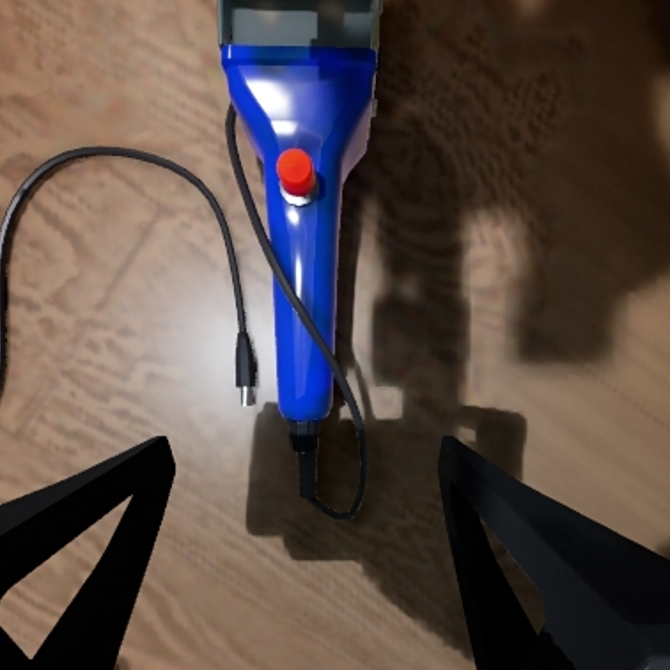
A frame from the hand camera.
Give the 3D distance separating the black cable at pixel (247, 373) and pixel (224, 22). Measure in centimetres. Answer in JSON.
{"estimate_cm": 12.6}

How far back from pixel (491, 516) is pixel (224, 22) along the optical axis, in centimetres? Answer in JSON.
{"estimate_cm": 6.7}

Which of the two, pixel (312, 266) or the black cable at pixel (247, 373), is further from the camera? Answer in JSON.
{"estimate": "black cable at pixel (247, 373)"}

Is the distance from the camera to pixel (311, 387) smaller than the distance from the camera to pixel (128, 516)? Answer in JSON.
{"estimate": false}

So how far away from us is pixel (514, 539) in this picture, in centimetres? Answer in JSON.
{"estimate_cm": 6.6}

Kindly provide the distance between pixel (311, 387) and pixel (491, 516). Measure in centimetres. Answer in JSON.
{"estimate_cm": 8.8}

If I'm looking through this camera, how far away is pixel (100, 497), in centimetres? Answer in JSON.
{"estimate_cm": 8.4}

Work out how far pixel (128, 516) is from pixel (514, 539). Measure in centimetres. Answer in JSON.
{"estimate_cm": 9.7}

